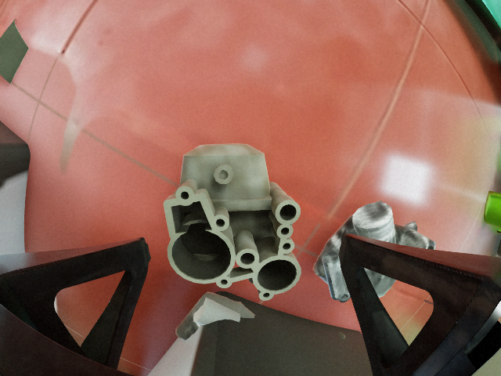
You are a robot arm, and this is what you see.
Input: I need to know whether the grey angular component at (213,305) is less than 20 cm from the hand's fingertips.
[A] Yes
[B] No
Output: A
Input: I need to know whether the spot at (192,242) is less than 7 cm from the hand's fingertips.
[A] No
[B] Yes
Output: B
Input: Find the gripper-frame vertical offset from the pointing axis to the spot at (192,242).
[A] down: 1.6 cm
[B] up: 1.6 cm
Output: A
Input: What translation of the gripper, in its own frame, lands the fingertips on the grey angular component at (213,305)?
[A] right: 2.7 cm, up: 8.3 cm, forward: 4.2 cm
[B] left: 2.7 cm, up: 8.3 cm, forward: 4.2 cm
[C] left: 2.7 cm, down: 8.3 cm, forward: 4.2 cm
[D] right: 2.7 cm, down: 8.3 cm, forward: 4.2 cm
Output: C
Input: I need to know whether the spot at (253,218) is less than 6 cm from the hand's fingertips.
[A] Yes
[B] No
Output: A
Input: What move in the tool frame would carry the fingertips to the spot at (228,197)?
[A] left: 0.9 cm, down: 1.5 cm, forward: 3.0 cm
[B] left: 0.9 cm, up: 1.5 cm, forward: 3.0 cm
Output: B
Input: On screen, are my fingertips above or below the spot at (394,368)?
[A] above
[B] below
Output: A
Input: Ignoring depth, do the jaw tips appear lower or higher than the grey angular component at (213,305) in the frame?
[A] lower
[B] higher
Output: B
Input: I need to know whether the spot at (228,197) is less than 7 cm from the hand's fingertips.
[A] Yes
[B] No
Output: A
